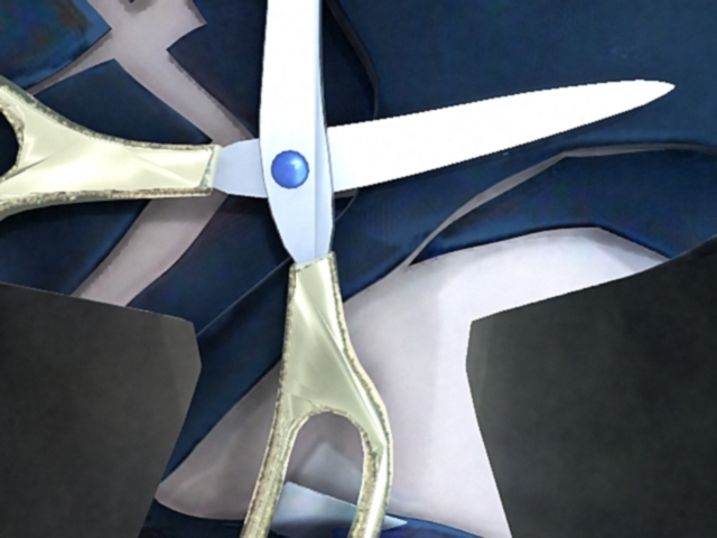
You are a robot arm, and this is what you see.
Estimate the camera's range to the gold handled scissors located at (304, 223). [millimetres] About 148 mm
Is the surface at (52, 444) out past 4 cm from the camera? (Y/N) Y
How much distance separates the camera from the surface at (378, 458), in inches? About 5.9 in
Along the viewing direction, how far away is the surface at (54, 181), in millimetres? About 144 mm
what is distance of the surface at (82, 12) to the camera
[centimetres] About 15.5 cm
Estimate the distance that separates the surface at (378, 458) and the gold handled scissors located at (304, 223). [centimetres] About 6.3 cm
